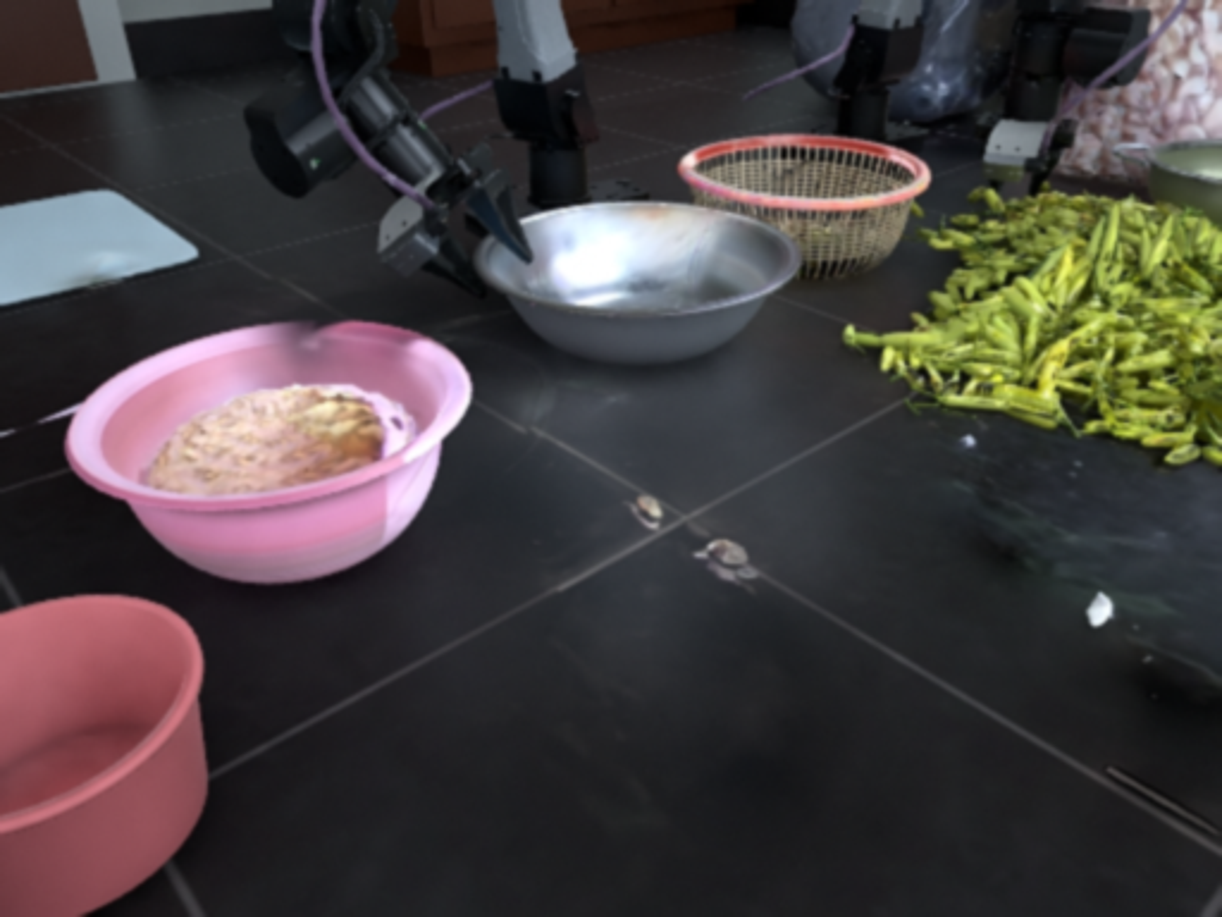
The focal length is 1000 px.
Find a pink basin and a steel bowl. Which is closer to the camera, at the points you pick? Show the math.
Pink basin: pixel (354, 512), depth: about 53.2 cm
Steel bowl: pixel (602, 292), depth: about 93.9 cm
Comparison: 53.2 < 93.9
Answer: pink basin
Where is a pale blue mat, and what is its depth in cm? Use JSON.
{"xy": [84, 244], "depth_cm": 107.6}
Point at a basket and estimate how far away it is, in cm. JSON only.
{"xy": [707, 187], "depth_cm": 92.5}
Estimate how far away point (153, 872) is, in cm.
41.5
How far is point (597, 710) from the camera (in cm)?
49.0
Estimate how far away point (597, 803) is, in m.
0.442
